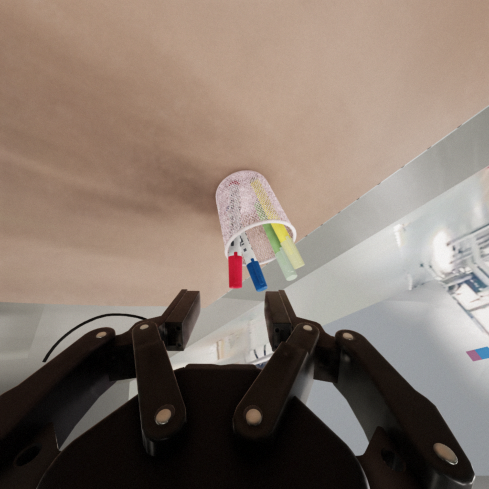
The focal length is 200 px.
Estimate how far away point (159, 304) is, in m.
0.530
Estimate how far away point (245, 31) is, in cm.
16.3
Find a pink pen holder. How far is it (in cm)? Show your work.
Pixel: (240, 175)
Opposite edges: (223, 179), (271, 261)
Apparent span = sqrt((271 - 223)^2 + (261 - 179)^2) = 95 px
True span: about 12.6 cm
Depth = focal length * true span / apparent span = 200 * 12.6 / 95 = 26.5 cm
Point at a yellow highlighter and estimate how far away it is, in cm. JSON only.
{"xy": [288, 241], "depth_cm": 24.3}
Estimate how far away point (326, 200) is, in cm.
35.6
